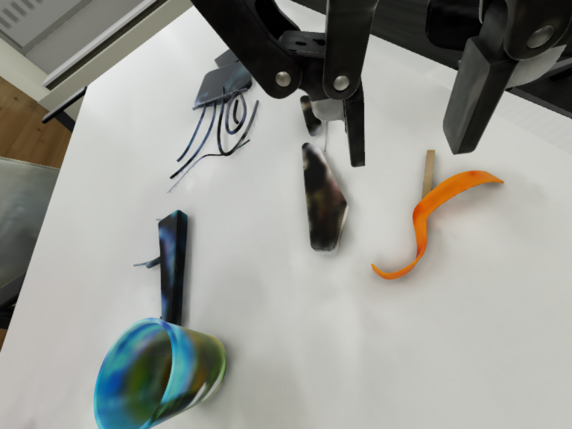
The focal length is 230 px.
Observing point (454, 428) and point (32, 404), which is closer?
point (454, 428)

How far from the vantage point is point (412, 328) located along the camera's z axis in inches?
6.92

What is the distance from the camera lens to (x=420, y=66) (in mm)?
300

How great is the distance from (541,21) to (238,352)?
10.38 inches

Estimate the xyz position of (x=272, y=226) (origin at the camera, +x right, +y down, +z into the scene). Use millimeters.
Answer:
(-15, 14, 271)

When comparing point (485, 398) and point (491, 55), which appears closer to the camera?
point (491, 55)

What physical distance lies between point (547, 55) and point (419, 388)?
0.191m

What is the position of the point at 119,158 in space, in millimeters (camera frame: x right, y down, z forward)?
(-379, -128, 522)

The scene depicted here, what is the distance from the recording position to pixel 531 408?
0.137m

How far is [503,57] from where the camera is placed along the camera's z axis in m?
0.069

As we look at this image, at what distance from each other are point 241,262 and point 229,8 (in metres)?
0.233

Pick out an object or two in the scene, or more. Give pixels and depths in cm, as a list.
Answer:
- cup [165,386]: 20.8 cm
- dark blue case [170,285]: 26.7 cm
- dark elongated block [316,171]: 26.6 cm
- light brown stick [430,153]: 23.1 cm

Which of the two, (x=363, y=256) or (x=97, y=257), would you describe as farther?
(x=97, y=257)

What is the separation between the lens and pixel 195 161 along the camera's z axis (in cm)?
39.1

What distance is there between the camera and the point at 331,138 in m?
0.300

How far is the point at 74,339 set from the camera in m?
0.307

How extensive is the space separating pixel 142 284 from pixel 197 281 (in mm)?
93

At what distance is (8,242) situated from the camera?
75.4cm
